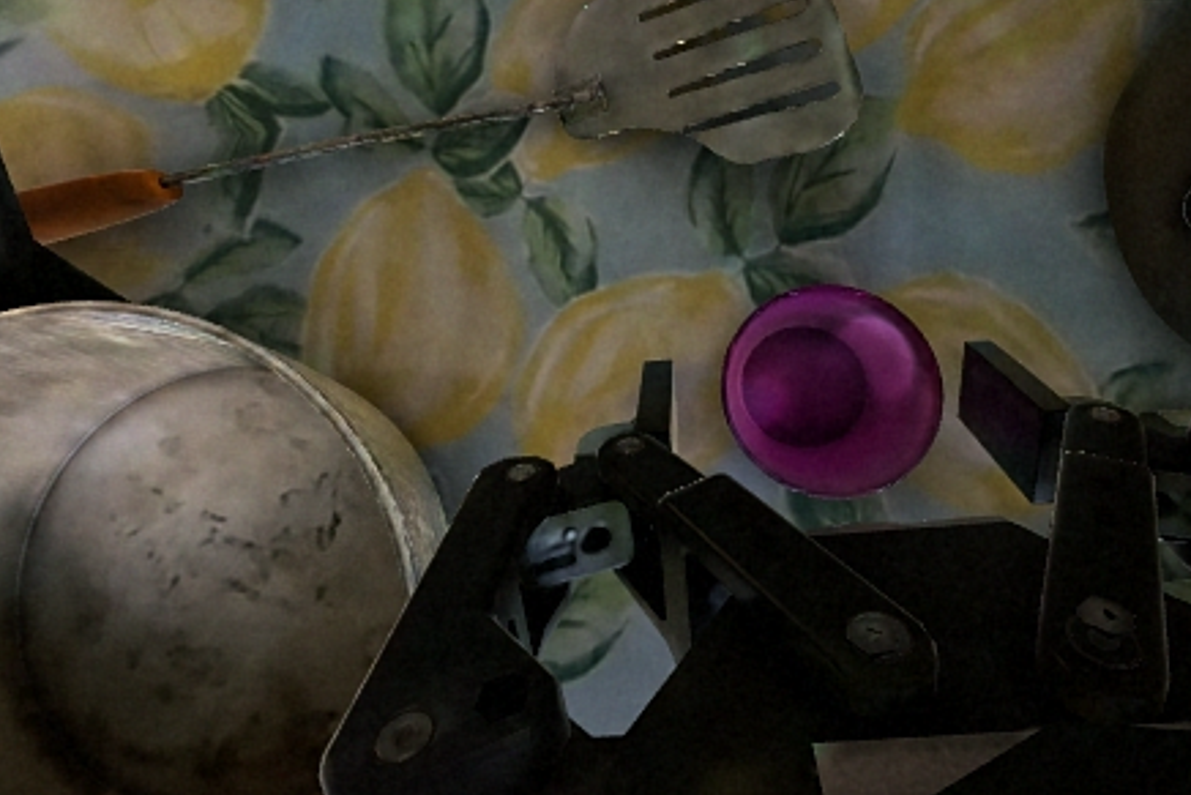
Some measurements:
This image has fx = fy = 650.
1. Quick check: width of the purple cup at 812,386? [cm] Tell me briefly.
The purple cup at 812,386 has a width of 5.2 centimetres.
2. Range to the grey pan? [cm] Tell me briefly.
Measured from the camera, the grey pan is 19.5 centimetres away.
